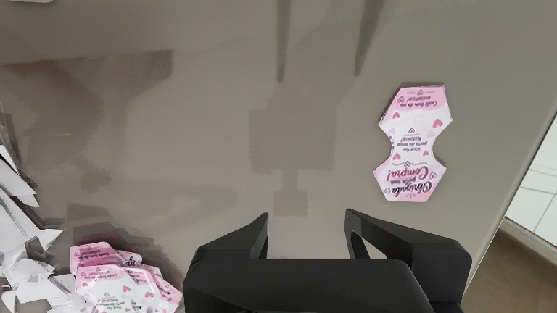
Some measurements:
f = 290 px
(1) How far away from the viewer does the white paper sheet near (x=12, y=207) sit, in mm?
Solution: Approximately 217 mm
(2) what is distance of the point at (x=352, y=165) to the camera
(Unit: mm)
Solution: Approximately 211 mm
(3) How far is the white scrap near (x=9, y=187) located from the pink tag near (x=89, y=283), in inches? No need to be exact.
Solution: Approximately 4 in
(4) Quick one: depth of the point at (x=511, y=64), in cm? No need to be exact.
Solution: Approximately 19 cm
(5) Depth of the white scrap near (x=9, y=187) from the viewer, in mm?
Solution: Approximately 214 mm
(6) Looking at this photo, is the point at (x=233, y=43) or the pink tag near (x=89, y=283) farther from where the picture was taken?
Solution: The pink tag near (x=89, y=283)
